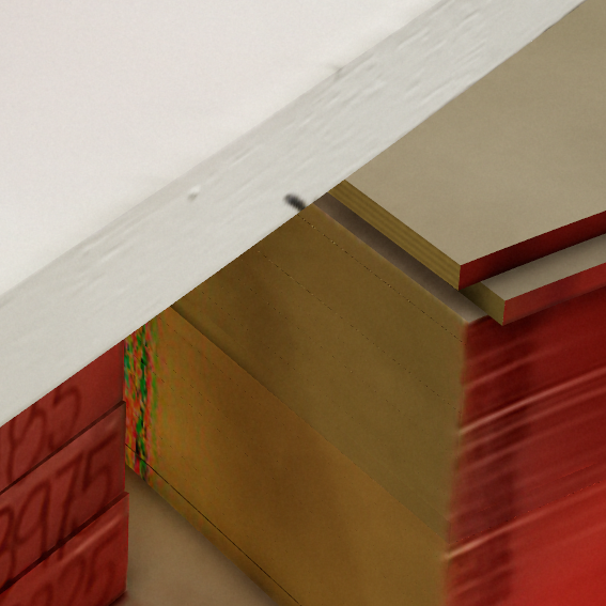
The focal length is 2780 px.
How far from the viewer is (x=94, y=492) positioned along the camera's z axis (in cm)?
83.5

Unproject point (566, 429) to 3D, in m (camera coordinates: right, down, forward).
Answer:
(0.075, 0.036, 0.786)

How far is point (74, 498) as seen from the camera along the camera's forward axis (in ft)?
2.711

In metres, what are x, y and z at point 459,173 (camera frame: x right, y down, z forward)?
(0.043, -0.036, 0.773)

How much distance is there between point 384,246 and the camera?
0.770 m

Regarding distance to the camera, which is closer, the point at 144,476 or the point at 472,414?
the point at 472,414

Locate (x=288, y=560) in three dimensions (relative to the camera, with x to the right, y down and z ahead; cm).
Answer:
(-0.5, 7.9, 85.7)

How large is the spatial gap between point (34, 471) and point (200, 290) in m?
0.088

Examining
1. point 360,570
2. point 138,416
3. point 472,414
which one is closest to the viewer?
point 472,414

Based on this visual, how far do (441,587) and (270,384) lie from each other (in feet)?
0.289

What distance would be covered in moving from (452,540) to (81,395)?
0.118 meters

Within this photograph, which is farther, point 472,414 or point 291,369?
point 291,369

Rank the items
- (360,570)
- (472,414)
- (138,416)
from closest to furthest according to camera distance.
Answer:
(472,414) < (360,570) < (138,416)

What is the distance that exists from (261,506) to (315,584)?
1.24 inches

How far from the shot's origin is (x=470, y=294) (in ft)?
2.452

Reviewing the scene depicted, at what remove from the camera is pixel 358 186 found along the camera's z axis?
76.6cm

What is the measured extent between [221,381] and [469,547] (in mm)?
113

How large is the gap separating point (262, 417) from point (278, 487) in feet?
0.074

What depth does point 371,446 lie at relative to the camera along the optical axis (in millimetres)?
798

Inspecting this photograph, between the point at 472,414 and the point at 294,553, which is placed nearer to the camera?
the point at 472,414

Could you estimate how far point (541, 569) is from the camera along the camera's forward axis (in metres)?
0.809

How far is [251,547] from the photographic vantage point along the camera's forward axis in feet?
2.865

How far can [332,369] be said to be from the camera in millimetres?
804
